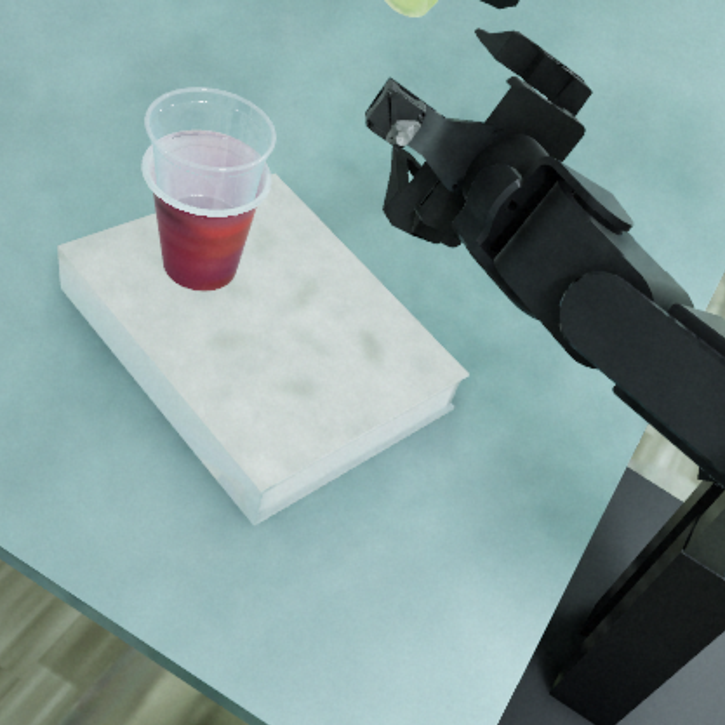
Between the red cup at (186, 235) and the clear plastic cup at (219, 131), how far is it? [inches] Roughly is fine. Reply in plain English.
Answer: The red cup at (186, 235) lies at a distance from the clear plastic cup at (219, 131) of about 3 inches.
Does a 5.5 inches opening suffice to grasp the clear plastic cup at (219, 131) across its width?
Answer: Yes
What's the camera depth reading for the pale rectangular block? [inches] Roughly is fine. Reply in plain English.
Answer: In this image, the depth of the pale rectangular block is roughly 23 inches.
